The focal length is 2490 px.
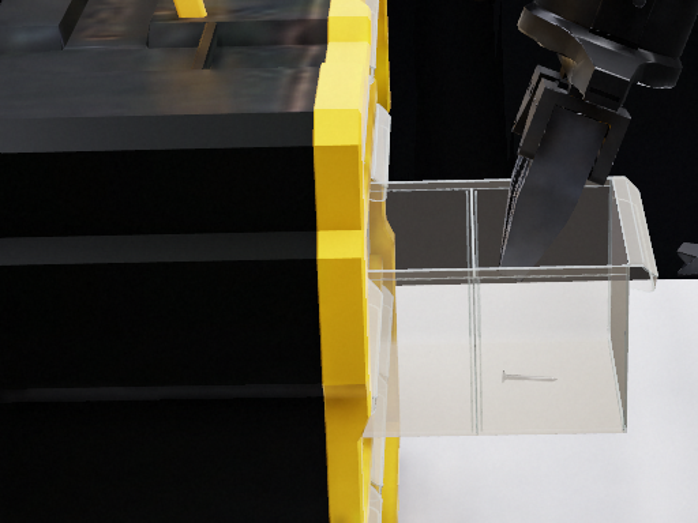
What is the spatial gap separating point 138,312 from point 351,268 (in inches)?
3.10

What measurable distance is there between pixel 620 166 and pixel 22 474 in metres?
2.197

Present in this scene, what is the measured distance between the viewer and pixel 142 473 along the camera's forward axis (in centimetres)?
92.6

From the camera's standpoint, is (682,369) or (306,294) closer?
(306,294)

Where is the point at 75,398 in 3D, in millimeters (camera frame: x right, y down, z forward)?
(-101, 50, 915)

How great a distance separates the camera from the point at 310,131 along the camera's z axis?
88.0 centimetres

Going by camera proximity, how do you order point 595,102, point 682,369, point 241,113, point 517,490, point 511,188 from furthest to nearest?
point 682,369 → point 517,490 → point 511,188 → point 595,102 → point 241,113

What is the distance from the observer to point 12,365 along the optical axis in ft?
2.968

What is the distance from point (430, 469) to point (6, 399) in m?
0.445

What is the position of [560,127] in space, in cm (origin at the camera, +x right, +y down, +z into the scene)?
(9.0, -5.7, 105.7)

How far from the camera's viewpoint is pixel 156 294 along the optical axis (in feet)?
2.929

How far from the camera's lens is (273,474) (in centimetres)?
92.5

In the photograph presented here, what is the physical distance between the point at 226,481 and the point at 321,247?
0.336 ft

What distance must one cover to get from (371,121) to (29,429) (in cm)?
32.6

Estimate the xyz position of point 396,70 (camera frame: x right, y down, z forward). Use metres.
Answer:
(0.053, -0.218, 2.825)

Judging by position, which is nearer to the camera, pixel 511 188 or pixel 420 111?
pixel 511 188

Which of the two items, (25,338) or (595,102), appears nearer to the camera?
(25,338)

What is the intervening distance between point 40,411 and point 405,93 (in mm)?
1947

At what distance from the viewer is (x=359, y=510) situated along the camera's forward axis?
928 millimetres

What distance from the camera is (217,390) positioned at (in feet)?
2.980

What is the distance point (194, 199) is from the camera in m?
0.887

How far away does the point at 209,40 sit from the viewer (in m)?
0.976

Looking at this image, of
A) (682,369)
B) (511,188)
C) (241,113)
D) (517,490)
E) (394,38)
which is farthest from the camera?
(394,38)
